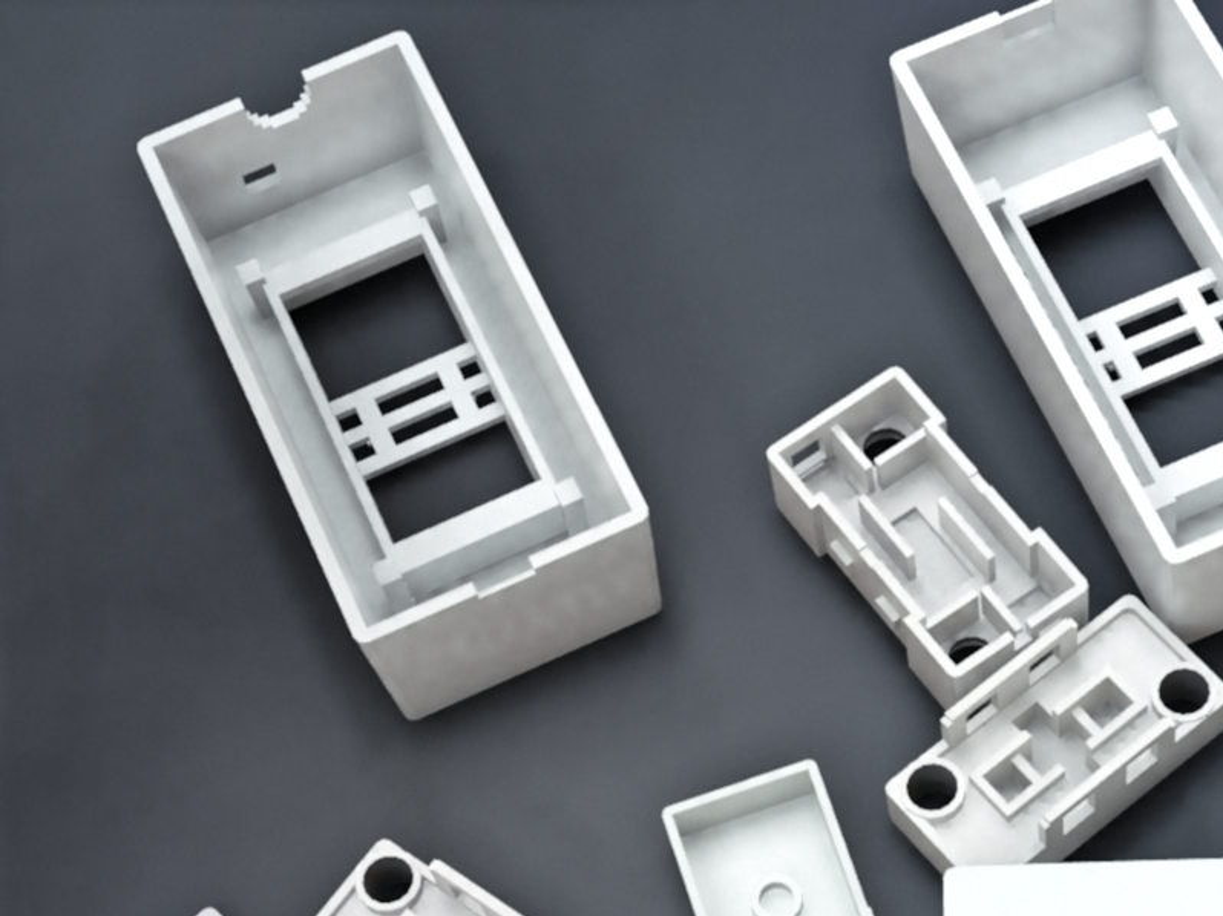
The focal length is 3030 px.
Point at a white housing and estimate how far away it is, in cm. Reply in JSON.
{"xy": [580, 516], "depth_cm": 36.4}
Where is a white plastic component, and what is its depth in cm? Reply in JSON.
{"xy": [1088, 703], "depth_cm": 34.8}
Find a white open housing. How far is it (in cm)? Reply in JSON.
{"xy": [1033, 114], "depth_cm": 38.5}
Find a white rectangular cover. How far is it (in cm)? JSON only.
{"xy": [779, 844], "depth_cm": 34.8}
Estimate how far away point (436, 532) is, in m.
0.362
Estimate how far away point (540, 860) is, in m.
0.353
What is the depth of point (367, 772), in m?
0.359
